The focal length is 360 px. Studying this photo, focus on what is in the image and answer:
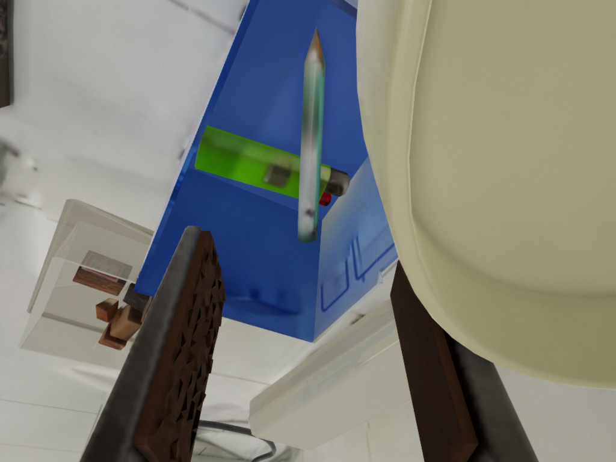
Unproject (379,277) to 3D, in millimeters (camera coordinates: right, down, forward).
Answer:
(29, 19, 147)

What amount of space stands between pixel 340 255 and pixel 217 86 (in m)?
0.116

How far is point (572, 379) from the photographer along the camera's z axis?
0.043 metres

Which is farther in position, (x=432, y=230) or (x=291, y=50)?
(x=291, y=50)

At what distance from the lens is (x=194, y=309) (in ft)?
0.249

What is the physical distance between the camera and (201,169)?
0.630ft

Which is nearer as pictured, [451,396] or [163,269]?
[451,396]

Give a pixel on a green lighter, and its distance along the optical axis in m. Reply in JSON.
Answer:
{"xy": [259, 163], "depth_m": 0.190}

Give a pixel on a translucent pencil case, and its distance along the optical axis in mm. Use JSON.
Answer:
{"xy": [300, 416], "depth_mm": 361}

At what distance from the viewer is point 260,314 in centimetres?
16.8

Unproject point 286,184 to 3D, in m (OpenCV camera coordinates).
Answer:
(-0.012, -0.025, 0.200)

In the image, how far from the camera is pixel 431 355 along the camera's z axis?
0.227 ft

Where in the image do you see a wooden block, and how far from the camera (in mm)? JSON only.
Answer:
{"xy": [107, 314], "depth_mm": 279}

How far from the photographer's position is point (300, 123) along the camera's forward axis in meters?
0.189

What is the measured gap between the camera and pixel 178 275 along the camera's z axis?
0.077 metres

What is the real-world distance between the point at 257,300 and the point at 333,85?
0.363ft

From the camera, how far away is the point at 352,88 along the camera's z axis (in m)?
0.178

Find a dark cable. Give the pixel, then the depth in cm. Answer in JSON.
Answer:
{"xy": [212, 423], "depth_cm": 42.6}

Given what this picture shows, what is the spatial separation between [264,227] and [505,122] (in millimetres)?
176

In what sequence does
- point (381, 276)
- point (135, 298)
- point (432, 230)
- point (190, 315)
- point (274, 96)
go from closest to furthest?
point (432, 230) → point (190, 315) → point (381, 276) → point (274, 96) → point (135, 298)
